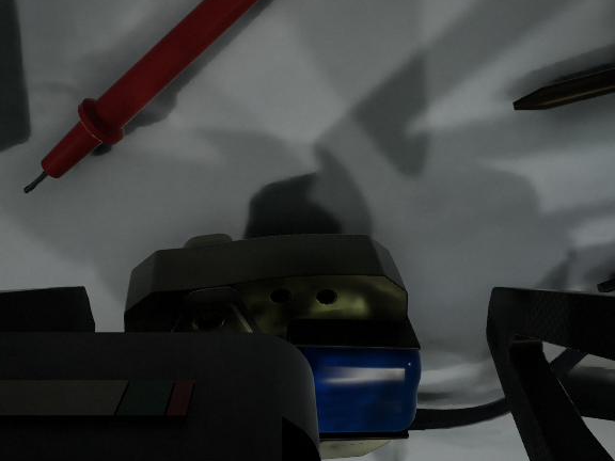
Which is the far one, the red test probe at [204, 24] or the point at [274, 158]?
the point at [274, 158]
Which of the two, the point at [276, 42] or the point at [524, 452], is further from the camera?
the point at [524, 452]
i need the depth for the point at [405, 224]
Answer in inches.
6.8 inches
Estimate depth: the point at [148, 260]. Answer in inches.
6.1 inches
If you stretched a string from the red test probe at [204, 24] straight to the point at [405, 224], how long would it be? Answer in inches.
3.0 inches
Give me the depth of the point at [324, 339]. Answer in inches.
5.7 inches
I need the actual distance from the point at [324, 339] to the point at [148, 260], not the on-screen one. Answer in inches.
2.0 inches
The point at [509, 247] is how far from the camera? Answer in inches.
6.8 inches
